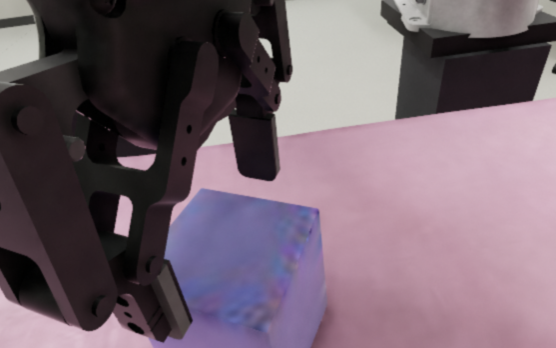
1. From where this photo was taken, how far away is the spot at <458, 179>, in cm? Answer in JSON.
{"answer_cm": 30.8}
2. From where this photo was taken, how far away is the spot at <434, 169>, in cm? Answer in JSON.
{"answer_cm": 32.0}
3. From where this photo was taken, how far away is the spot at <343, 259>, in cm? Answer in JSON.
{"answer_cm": 25.6}
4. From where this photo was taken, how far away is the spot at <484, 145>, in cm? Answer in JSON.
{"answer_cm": 34.0}
